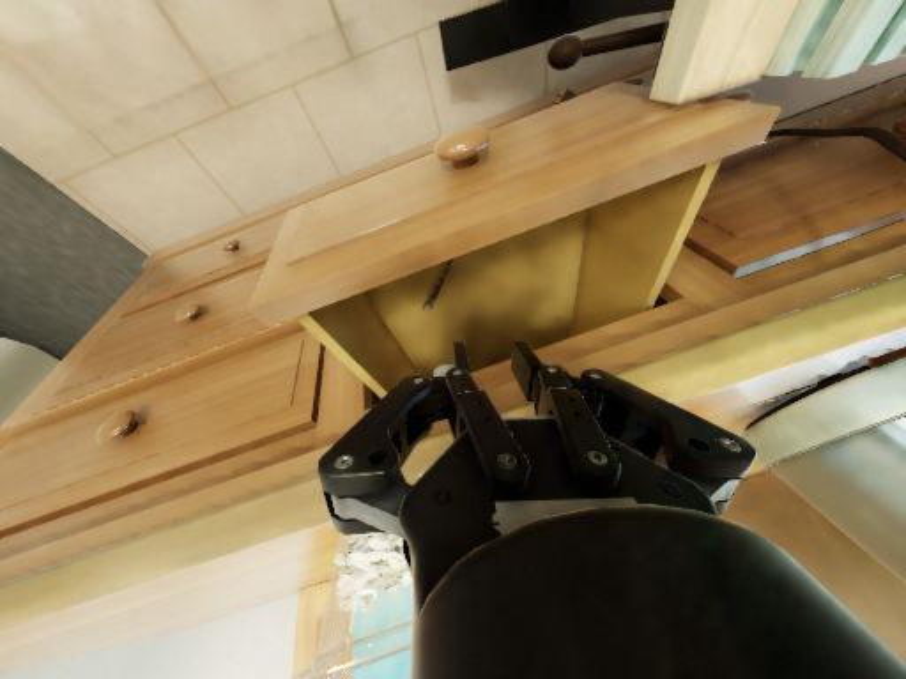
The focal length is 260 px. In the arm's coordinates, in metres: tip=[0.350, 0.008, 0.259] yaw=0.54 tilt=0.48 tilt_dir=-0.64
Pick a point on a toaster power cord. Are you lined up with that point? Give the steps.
Toaster power cord: pixel (894, 147)
Where the gripper would land: (435, 227)
Error right in the picture ≈ 0.339 m
Error up in the picture ≈ 0.091 m
Picture right, in the arm's axes = (cos(yaw), sin(yaw)) = (cos(0.54), sin(0.54)) = (0.858, 0.514)
Picture up, in the arm's axes = (-sin(yaw), cos(yaw)) = (-0.514, 0.858)
Move = error right · picture right + error up · picture up = 0.339 · (0.858, 0.514) + 0.091 · (-0.514, 0.858) = (0.244, 0.252) m
Target = tip + move = (0.350, 0.008) + (0.244, 0.252) = (0.594, 0.260) m
Length of the move = √(0.244² + 0.252²) = 0.351 m
Lined up (within 0.02 m)? 0.351 ≥ 0.02, so no
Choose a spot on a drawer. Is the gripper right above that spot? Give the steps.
Drawer: pixel (179, 421)
Where the gripper would land: (435, 227)
Error right in the picture ≈ -0.335 m
Error up in the picture ≈ -0.179 m
Picture right, in the arm's axes = (cos(yaw), sin(yaw)) = (cos(0.54), sin(0.54)) = (0.858, 0.514)
Picture up, in the arm's axes = (-sin(yaw), cos(yaw)) = (-0.514, 0.858)
Move = error right · picture right + error up · picture up = -0.335 · (0.858, 0.514) + (-0.179) · (-0.514, 0.858) = (-0.195, -0.326) m
Target = tip + move = (0.350, 0.008) + (-0.195, -0.326) = (0.155, -0.318) m
Length of the move = √((-0.195)² + (-0.326)²) = 0.380 m
Lined up (within 0.02 m)? 0.380 ≥ 0.02, so no
